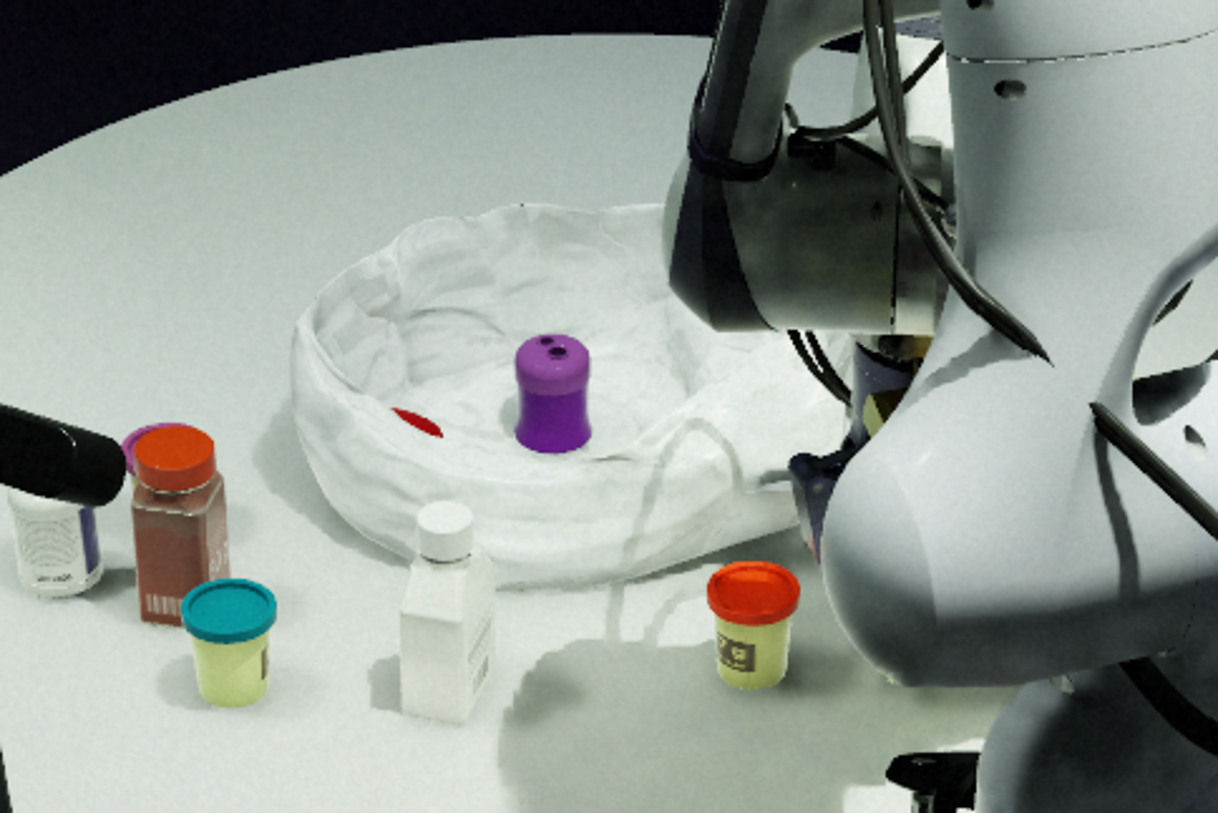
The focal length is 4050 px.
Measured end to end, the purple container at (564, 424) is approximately 7 centimeters.
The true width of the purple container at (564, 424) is 4 centimeters.
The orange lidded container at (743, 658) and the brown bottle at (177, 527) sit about 31 centimeters from each other.
